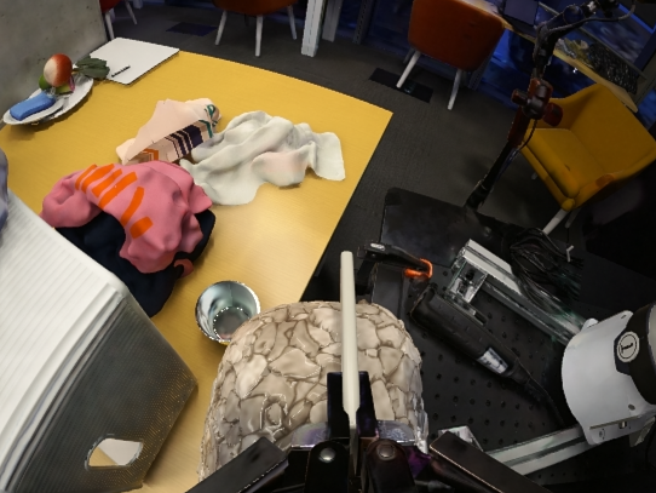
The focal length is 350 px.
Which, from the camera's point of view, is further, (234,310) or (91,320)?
(234,310)

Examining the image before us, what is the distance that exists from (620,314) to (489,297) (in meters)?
0.20

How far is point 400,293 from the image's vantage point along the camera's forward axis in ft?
1.52

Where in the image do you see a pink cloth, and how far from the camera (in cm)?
(170, 191), 38.4 cm

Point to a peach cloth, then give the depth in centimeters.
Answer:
[191,122], 50.3 centimeters

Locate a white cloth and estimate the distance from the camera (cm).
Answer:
(240,170), 56.4 cm

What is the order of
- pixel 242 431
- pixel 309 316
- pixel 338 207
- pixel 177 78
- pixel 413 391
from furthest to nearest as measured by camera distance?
1. pixel 177 78
2. pixel 338 207
3. pixel 309 316
4. pixel 413 391
5. pixel 242 431

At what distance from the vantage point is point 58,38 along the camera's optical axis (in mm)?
626

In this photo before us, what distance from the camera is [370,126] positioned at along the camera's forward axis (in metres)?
0.71

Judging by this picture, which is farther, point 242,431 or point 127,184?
point 127,184

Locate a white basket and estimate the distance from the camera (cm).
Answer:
(1, 351), 12.8 cm

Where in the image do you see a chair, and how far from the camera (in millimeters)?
(568, 155), 1353 millimeters

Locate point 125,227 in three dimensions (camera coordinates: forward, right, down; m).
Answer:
(0.360, -0.240, -0.025)

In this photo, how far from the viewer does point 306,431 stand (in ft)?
0.34

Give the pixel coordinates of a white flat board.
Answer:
[130,53]

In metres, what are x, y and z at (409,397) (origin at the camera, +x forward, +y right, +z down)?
(0.148, 0.039, 0.071)

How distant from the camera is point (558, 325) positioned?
42.5cm

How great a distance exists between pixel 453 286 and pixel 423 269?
0.05 meters

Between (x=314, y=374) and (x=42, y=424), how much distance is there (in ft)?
0.52

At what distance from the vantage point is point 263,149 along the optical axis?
561mm

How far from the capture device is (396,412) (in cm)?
13.8

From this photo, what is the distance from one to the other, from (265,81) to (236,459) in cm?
81.7

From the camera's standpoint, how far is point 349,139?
674 millimetres
